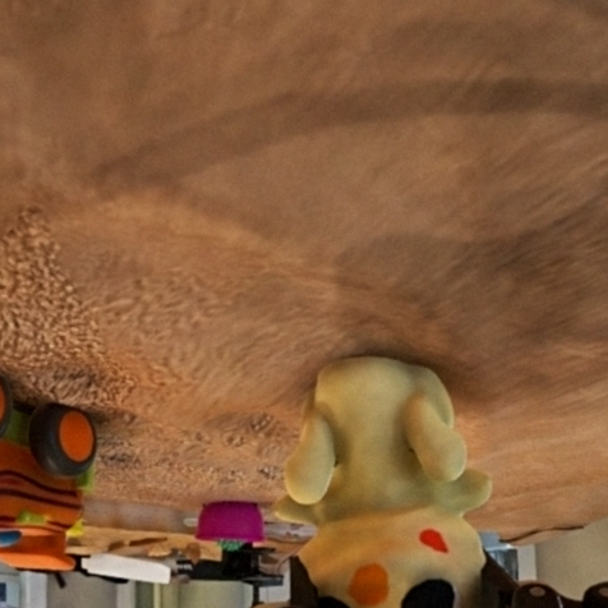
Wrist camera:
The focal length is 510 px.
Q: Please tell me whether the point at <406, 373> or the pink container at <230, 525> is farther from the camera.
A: The pink container at <230, 525>
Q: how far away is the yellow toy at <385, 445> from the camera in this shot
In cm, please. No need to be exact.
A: Roughly 14cm
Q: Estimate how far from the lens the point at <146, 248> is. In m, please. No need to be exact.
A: Roughly 0.10m
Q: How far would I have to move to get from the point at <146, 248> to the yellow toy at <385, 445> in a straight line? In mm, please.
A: Roughly 85mm
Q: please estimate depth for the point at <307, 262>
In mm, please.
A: Roughly 102mm
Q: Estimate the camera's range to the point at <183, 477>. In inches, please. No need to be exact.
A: Roughly 11in
